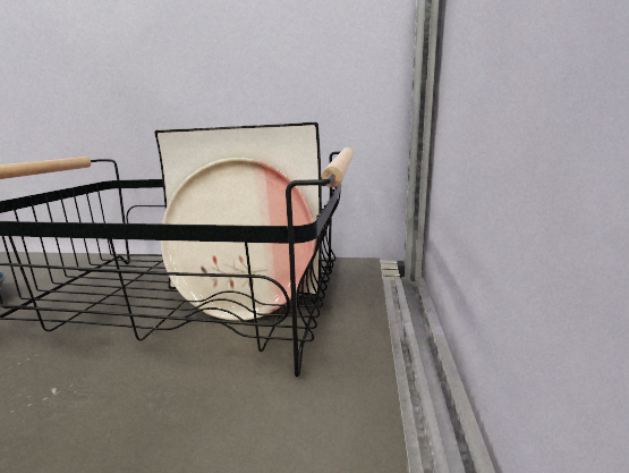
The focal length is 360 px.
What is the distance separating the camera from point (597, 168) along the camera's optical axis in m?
0.203

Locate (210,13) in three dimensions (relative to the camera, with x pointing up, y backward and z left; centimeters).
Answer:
(38.4, -62.7, 18.0)

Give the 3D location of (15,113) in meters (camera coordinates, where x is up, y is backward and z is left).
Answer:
(0.250, -0.720, 0.612)

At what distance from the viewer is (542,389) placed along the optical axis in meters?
0.251

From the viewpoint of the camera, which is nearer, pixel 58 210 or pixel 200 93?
pixel 200 93

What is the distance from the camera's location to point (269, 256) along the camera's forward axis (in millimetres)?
465

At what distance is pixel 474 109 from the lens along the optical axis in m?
0.416

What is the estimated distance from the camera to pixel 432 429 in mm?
309

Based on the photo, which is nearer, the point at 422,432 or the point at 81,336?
the point at 422,432

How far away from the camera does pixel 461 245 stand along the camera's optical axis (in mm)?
451

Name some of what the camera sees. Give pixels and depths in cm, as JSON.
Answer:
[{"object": "black wire rack", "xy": [65, 230], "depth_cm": 33.0}]

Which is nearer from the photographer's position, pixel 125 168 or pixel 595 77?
pixel 595 77

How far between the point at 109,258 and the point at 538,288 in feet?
2.388

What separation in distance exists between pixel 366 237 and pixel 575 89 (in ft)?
1.621

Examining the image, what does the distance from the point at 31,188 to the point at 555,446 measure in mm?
962

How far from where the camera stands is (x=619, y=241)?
0.185 m

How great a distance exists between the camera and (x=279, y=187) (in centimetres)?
46.4

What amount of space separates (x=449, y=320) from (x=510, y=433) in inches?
8.26
